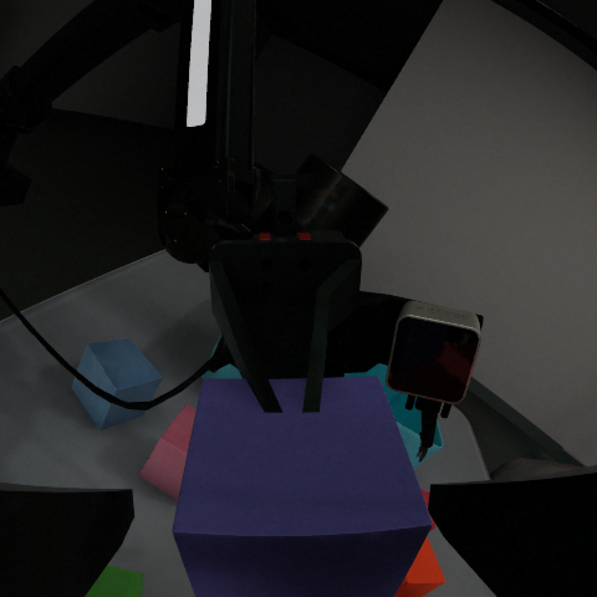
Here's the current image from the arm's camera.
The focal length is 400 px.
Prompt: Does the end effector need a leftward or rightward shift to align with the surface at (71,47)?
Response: left

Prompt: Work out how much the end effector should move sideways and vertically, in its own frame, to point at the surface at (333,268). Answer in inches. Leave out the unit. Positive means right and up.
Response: 0.9, 3.1

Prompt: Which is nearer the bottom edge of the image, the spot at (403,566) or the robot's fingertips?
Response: The spot at (403,566).

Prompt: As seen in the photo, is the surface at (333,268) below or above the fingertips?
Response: Above.

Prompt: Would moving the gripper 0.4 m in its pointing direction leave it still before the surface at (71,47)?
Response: No.

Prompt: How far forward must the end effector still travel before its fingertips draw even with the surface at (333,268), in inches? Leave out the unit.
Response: 1.5

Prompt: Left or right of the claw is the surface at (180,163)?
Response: left

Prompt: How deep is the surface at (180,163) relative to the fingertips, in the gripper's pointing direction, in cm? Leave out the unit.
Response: 15.4

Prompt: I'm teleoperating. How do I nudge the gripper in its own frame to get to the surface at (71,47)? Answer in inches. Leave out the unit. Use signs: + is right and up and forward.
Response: -8.0, 13.3, 7.5

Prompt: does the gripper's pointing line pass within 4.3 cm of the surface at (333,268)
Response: No.

